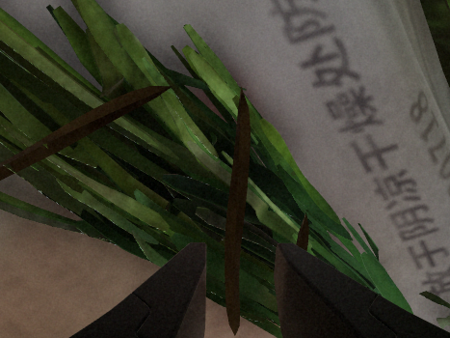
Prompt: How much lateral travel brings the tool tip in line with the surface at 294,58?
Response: 0.7 inches right.

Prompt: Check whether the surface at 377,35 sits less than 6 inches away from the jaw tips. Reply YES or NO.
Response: YES.

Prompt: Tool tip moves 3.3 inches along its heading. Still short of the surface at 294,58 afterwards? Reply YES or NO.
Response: NO.

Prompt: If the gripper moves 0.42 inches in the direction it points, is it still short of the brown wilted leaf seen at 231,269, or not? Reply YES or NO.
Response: YES.

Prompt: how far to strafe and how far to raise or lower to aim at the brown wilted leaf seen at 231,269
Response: 0.0 inches left and 0.6 inches down.

